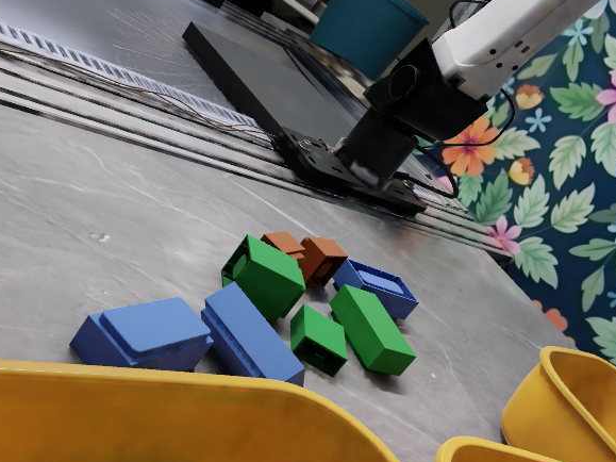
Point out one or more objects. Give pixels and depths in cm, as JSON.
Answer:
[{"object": "long green toy brick", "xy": [347, 306], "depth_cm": 54.2}]

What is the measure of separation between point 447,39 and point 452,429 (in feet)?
1.224

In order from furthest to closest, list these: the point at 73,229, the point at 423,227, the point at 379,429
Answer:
the point at 423,227
the point at 379,429
the point at 73,229

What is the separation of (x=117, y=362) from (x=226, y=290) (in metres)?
0.090

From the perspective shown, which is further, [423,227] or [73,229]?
[423,227]

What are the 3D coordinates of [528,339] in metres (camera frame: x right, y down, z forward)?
(0.224, 0.110, 0.801)

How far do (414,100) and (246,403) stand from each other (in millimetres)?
492

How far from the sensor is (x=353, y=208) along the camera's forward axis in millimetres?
786

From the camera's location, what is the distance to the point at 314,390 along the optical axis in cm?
45.8

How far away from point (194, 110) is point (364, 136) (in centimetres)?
18.3

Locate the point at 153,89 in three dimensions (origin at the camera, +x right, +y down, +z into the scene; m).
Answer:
(-0.137, -0.125, 0.693)

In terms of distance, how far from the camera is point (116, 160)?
54.5 cm

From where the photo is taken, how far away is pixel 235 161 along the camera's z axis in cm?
68.3

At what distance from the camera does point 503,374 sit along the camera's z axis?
2.210 feet

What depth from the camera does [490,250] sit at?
1001 mm

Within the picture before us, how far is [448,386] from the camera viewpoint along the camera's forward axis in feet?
1.903

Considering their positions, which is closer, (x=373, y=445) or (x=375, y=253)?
(x=373, y=445)

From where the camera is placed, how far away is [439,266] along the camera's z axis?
2.666 feet
